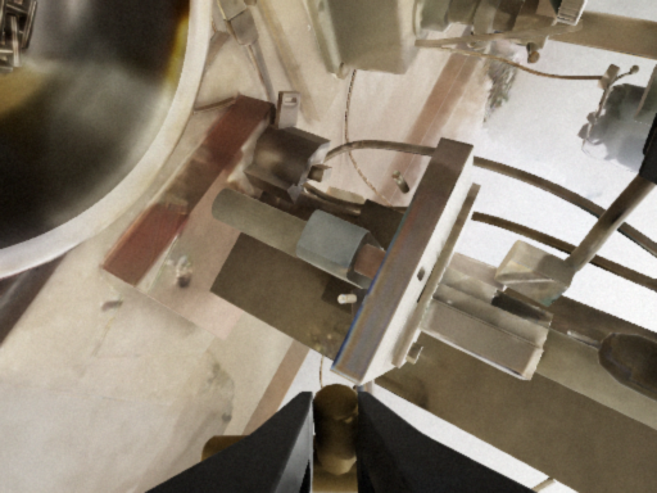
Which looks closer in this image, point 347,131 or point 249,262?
point 249,262

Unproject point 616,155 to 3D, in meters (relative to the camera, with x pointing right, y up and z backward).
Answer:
(0.569, 0.179, -0.820)

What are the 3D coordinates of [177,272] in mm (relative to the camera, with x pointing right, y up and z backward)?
(-188, -33, -518)

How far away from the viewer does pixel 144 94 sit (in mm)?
476

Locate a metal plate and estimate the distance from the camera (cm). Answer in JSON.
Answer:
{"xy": [390, 307], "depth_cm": 25.3}

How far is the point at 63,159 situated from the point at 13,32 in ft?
0.401

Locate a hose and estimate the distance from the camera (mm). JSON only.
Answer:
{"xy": [528, 233], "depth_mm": 438}

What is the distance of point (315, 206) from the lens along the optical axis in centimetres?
58.8

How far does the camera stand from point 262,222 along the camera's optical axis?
19.54 inches

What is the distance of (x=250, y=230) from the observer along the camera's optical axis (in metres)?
0.506

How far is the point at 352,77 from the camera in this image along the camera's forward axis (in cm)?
108.3

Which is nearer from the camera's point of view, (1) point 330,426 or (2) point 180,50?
(1) point 330,426

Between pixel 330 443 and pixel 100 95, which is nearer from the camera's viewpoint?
pixel 330 443

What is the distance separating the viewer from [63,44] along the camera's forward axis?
44.3 centimetres

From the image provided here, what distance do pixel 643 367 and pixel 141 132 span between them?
511mm

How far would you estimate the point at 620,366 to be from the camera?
27.9 cm

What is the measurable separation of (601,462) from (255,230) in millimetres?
448

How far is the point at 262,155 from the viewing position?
0.551 meters

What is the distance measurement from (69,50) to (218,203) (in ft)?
0.735
